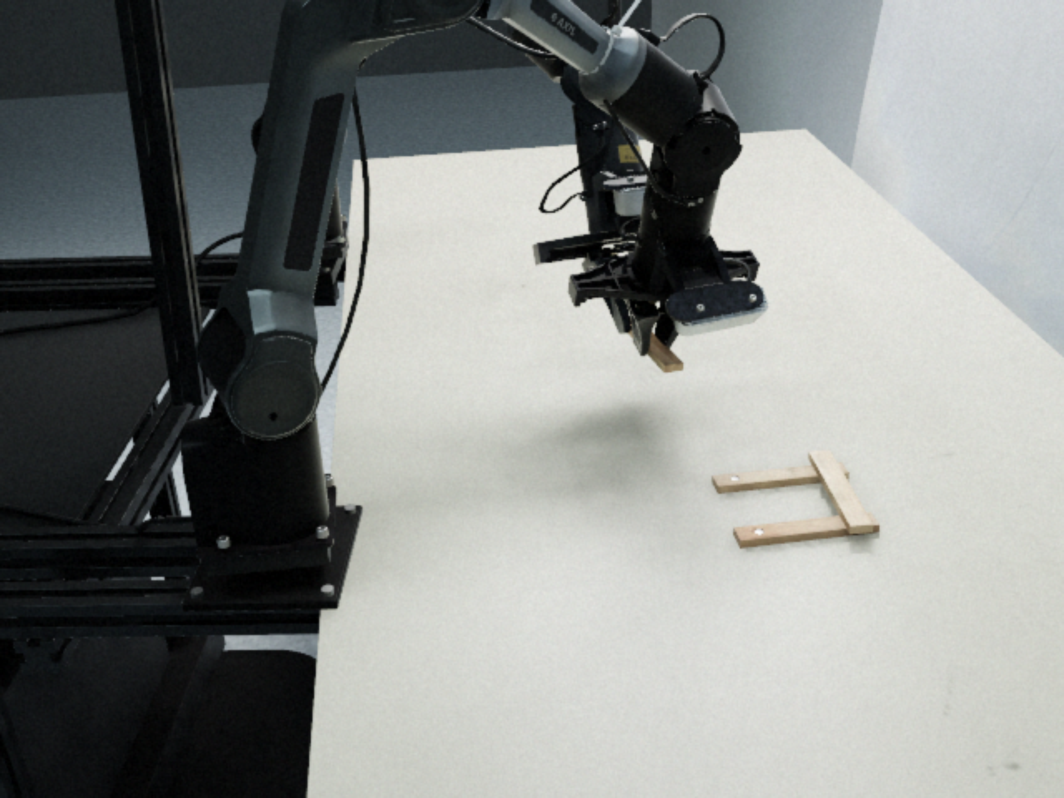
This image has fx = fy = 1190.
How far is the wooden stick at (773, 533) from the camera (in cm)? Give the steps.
Physical size ≈ 8.5 cm
Opposite edges: (735, 538), (844, 525)
Apparent size = √((844 - 735)² + (538 - 525)²) = 110 px
Distance = focal length · physical size / apparent size = 1190 · 8.5 / 110 = 92.0 cm
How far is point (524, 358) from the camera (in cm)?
118.6
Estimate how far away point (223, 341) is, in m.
0.796
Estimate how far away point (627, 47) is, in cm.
81.8
